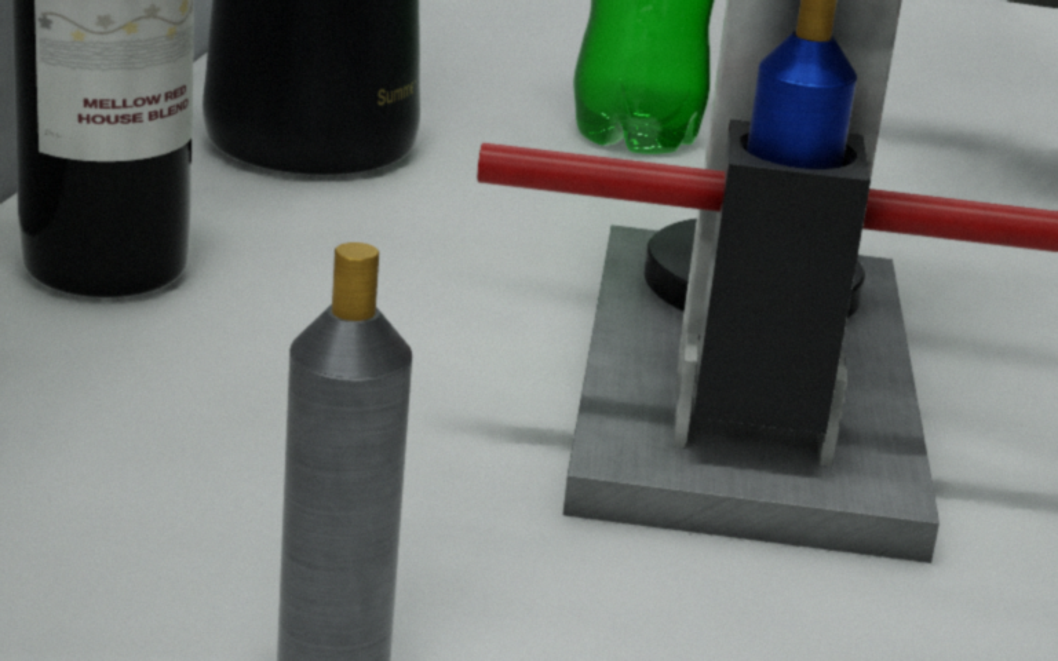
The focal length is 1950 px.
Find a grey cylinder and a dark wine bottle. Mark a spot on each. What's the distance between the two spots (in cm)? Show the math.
Grey cylinder: at (346, 548), depth ≈ 45.1 cm
Dark wine bottle: at (117, 182), depth ≈ 67.0 cm
Offset across the image ≈ 14.2 cm
Depth offset = 67.0 − 45.1 = 21.9 cm
Total distance = √(offset across the image² + depth offset²) = √(14.2² + 21.9²) = 26.1 cm
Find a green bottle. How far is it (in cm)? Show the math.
Location: (657, 44)
Opposite edges: (574, 72), (710, 78)
Size in the image = √((710 − 574)² + (78 − 72)²) = 136 px
Actual size ≈ 6.1 cm
Depth = focal length × actual size ÷ size in the image = 1950 × 6.1 ÷ 136 = 87.5 cm
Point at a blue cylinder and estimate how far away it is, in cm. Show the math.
Location: (816, 81)
Opposite edges: (757, 75), (855, 89)
Size in the image = √((855 − 757)² + (89 − 75)²) = 99 px
Actual size ≈ 2.8 cm
Depth = focal length × actual size ÷ size in the image = 1950 × 2.8 ÷ 99 = 55.2 cm
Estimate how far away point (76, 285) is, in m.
0.686
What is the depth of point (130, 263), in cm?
68.5
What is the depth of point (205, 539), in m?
0.554
